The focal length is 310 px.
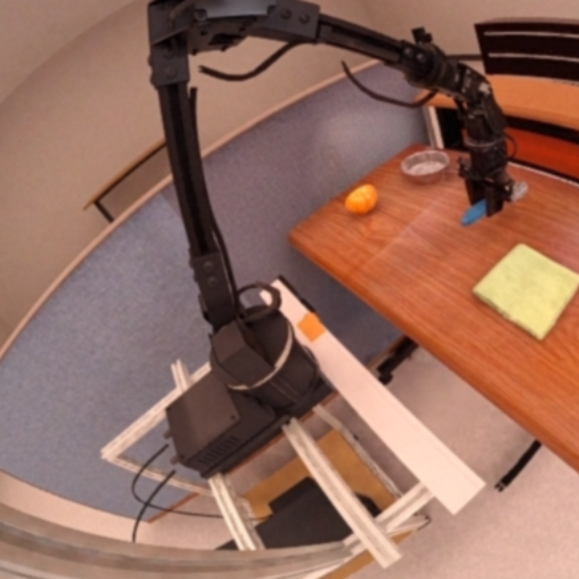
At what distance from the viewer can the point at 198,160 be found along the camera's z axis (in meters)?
0.204

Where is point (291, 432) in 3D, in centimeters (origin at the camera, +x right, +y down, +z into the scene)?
(-0.1, 16.3, 33.0)

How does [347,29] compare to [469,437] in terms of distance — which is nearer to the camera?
[347,29]

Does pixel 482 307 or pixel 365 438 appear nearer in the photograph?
pixel 482 307

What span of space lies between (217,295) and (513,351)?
303 millimetres

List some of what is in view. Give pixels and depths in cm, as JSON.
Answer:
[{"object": "silver metal vessel", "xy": [428, 170], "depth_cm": 54.5}, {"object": "cloth", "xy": [518, 280], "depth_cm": 30.2}]

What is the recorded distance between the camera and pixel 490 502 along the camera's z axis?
0.558m

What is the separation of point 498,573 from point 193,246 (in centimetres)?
96.9

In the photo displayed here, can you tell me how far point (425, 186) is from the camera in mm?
516

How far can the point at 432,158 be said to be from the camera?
21.54 inches

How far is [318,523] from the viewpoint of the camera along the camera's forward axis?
390mm

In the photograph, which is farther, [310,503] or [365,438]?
[365,438]

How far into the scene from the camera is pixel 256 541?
10.25 inches

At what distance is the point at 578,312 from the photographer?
0.240 m

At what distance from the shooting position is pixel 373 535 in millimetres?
215

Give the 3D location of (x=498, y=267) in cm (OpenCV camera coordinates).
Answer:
(26.2, -2.7, 32.7)

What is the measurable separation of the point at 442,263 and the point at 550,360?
19.9cm

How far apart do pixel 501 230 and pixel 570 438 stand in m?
0.304
